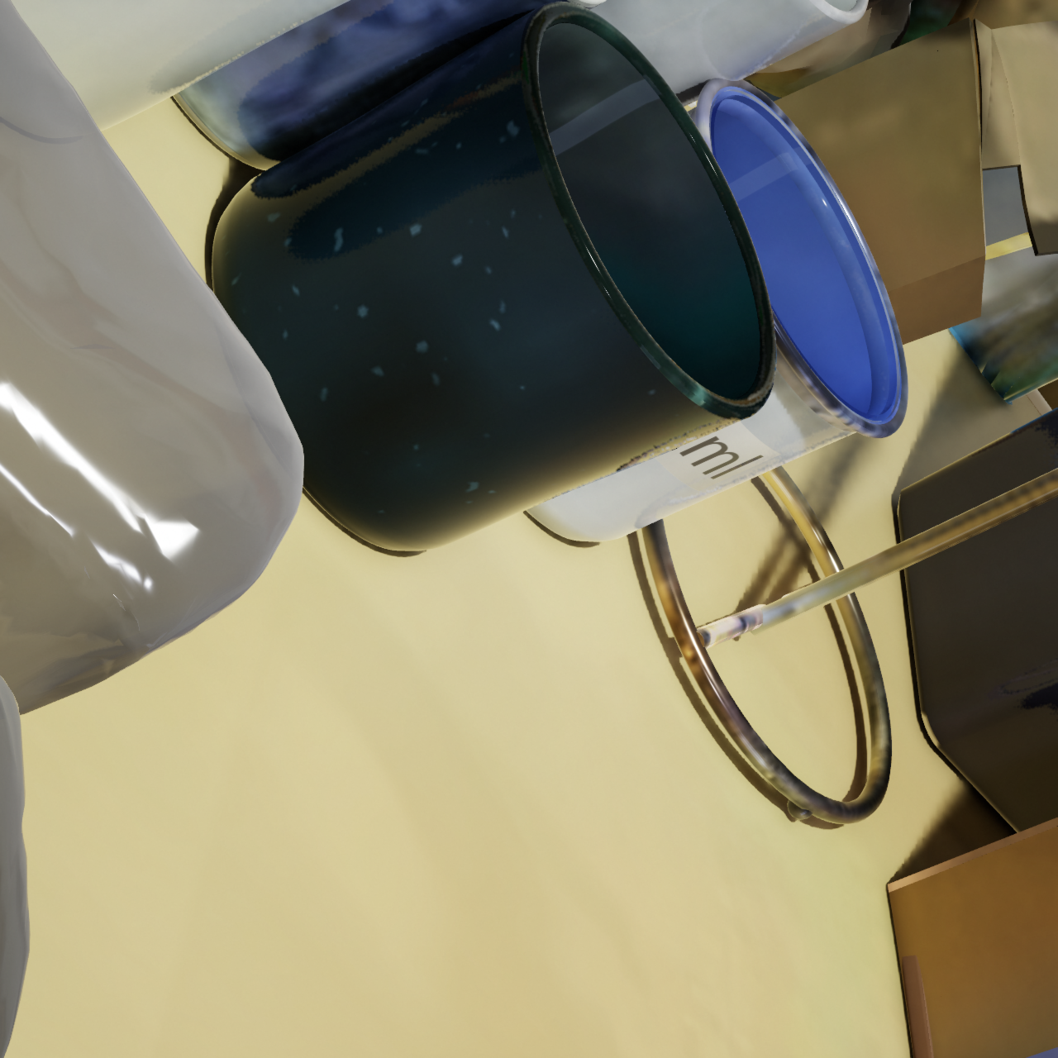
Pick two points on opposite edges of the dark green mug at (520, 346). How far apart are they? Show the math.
True size ≈ 9.7 cm
Edge pixels: (402, 90), (584, 485)
Size in the image = √((584 - 402)² + (485 - 90)²) = 435 px
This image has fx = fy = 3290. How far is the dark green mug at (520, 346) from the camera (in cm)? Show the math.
Depth = focal length × true size / size in the image = 3290 × 9.7 / 435 = 73.4 cm
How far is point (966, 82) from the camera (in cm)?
93.1
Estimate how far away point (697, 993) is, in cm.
81.6
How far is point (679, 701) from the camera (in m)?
0.879
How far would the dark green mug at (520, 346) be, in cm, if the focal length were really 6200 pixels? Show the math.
Depth = focal length × true size / size in the image = 6200 × 9.7 / 435 = 138.3 cm
